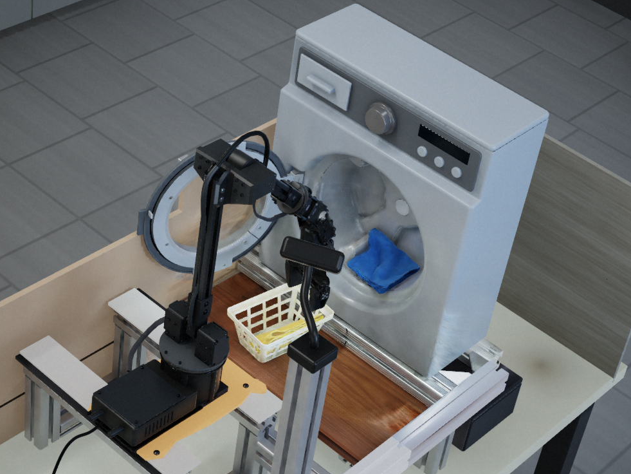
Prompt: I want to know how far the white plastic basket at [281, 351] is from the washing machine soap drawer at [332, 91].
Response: About 0.44 m

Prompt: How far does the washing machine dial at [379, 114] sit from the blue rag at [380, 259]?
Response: About 0.33 m

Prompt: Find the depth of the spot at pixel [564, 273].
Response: About 2.48 m

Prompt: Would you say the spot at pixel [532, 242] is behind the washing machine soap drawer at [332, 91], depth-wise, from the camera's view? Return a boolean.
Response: True

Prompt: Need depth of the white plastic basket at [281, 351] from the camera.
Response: About 2.31 m

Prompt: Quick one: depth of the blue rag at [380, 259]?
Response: About 2.34 m

